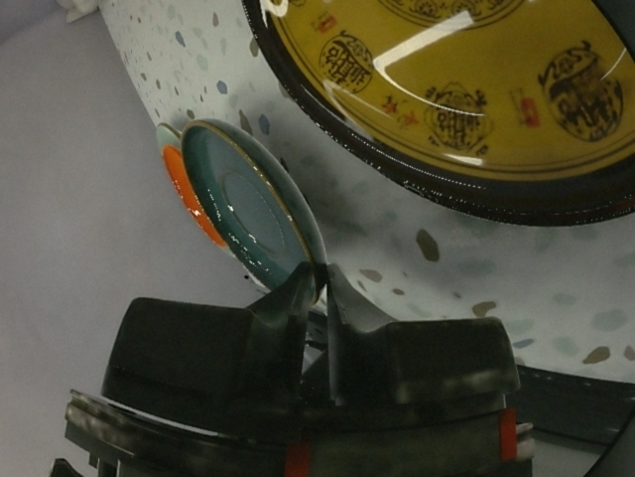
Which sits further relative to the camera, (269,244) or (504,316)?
(269,244)

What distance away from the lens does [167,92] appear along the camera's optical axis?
255 millimetres

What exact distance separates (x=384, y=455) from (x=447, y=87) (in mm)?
87

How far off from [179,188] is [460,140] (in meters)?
0.385

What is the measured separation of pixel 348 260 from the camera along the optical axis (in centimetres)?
19.6

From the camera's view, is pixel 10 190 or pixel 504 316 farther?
pixel 10 190

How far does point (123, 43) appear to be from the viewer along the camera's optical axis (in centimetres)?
27.3

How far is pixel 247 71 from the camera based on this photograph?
14.3 centimetres

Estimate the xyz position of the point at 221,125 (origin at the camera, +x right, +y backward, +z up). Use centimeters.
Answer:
(-4.5, -11.6, 5.3)

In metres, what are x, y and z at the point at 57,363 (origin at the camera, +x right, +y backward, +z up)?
(-0.458, -0.289, -0.219)

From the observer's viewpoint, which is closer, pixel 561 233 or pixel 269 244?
pixel 561 233

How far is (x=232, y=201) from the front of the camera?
189 mm

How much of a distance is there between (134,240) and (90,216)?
0.091 m

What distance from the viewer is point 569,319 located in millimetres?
84

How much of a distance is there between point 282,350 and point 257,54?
0.486 ft

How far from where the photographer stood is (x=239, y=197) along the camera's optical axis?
6.88 inches

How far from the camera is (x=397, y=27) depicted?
64mm

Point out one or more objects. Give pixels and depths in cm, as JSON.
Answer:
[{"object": "dark teal plate", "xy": [274, 205], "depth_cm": 14.3}]
